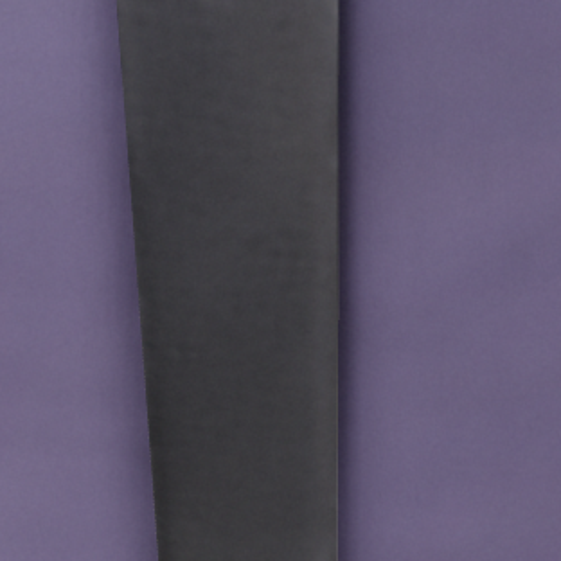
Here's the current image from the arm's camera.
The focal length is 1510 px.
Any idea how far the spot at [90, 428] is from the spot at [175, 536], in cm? Looks like 1.2 cm.
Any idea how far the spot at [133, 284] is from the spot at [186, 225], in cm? Looks like 0.9 cm.
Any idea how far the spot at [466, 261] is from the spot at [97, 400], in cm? Looks like 3.3 cm.
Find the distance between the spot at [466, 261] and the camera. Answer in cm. Close to 11.9 cm.
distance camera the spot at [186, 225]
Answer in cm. Depth: 11.5 cm.
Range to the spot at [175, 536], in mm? Approximately 131 mm.
